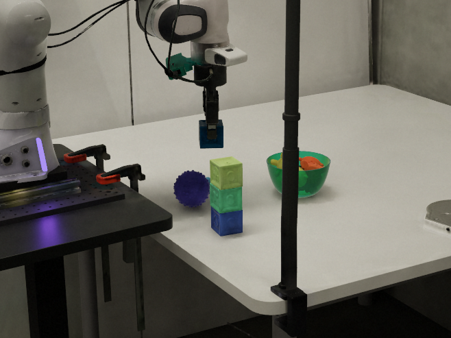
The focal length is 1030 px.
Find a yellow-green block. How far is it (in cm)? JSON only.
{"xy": [231, 177], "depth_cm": 219.7}
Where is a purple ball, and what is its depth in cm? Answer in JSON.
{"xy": [188, 186], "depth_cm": 235.8}
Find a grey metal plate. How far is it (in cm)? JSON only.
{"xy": [448, 214], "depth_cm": 224.1}
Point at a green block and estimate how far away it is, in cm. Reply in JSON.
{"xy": [232, 197], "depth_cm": 221.2}
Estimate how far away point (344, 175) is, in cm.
257.8
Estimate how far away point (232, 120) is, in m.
3.09
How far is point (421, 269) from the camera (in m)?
2.06
